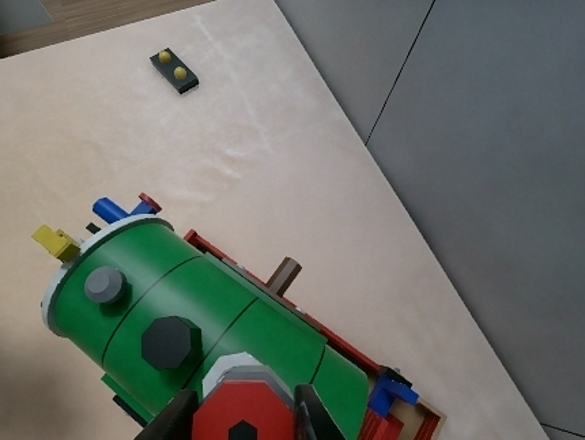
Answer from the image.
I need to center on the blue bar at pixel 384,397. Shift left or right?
right
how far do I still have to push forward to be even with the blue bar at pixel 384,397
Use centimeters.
15.5
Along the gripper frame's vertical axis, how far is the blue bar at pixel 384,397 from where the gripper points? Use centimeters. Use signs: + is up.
-12.1
